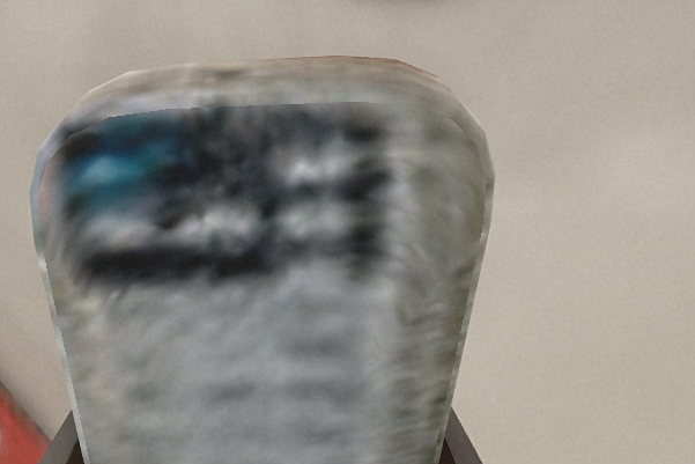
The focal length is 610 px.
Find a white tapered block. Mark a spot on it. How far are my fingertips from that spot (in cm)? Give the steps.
Where the fingertips would meet: at (262, 442), depth ≈ 12.1 cm
White tapered block: at (241, 287), depth ≈ 8.6 cm
Forward = object depth − fingertip depth = 8.6 − 12.1 = -3.5 cm
Right of the fingertips ≈ -0.2 cm
Down from the fingertips ≈ -3.8 cm
Straight-line distance = √(forward² + right² + down²) = √((-3.5)² + (-0.2)² + (-3.8)²) = 5.2 cm
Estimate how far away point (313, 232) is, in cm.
8.2
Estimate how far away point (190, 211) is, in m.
0.08
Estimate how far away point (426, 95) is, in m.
0.07
